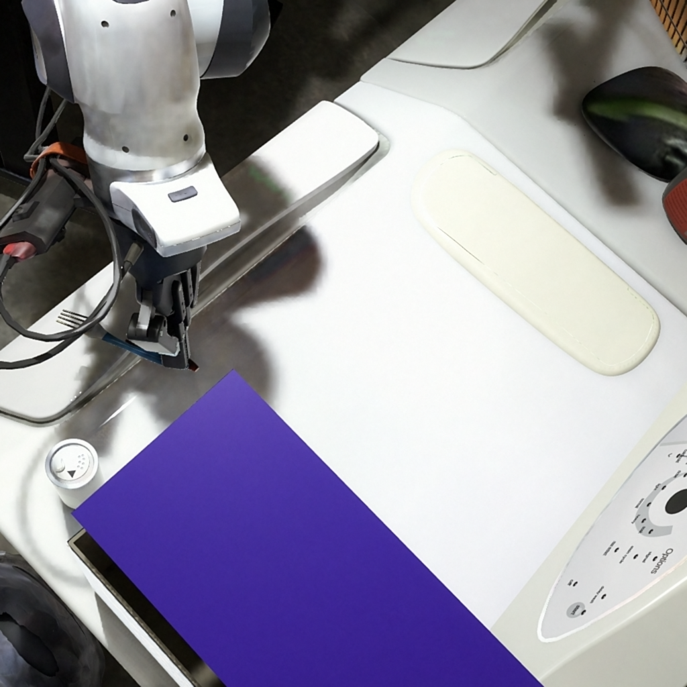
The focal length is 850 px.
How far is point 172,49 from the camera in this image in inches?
21.64

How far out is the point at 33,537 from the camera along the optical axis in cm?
75.2

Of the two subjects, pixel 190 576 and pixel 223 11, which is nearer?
pixel 190 576

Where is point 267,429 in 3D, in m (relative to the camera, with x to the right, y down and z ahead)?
(-0.047, 0.053, 0.522)

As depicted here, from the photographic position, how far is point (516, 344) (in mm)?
914

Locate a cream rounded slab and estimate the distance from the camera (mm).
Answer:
(479, 241), 946 mm

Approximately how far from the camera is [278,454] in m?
0.518

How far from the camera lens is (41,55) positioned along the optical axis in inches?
23.70

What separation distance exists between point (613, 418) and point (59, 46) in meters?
0.646

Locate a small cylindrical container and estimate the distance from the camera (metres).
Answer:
[80, 465], 0.697 metres

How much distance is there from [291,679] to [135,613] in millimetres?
108

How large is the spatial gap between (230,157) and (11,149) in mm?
511

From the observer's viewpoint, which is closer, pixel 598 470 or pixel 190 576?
pixel 190 576

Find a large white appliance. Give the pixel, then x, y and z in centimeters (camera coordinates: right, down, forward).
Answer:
(259,197), at (-9.6, -16.7, 97.1)

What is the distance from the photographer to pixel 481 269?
93.4cm

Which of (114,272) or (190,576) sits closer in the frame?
(190,576)

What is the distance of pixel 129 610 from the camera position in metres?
0.518

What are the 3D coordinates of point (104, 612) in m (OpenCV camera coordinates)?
(-0.209, 0.235, 0.740)

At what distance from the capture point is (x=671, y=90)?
1.072 m

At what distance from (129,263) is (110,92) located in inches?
4.79
